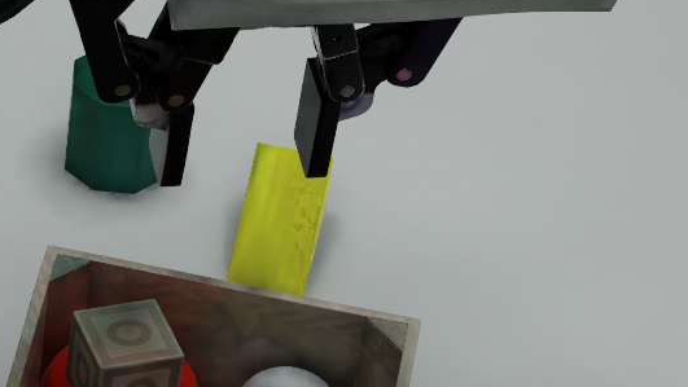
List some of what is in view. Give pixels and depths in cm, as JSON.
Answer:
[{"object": "picture cube", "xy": [148, 359], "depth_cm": 121.7}]

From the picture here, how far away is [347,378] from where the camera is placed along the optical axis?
1.29 meters

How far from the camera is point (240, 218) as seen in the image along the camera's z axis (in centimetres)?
138.1

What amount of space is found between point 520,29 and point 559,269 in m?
0.15

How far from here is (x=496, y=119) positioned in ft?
4.83

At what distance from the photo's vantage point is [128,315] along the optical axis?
4.043 ft

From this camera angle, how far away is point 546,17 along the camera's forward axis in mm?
1533

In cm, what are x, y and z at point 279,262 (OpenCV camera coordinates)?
(-2.4, 2.5, 137.3)

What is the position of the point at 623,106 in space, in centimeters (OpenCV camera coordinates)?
(11.1, -3.4, 149.1)

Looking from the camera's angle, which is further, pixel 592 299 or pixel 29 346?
pixel 592 299

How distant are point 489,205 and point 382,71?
208 mm

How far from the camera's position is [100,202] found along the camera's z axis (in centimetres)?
139.8

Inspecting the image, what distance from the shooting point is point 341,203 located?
141.8 cm

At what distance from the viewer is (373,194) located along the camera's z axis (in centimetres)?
142.5

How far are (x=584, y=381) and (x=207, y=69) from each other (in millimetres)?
227

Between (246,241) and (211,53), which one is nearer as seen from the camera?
(211,53)
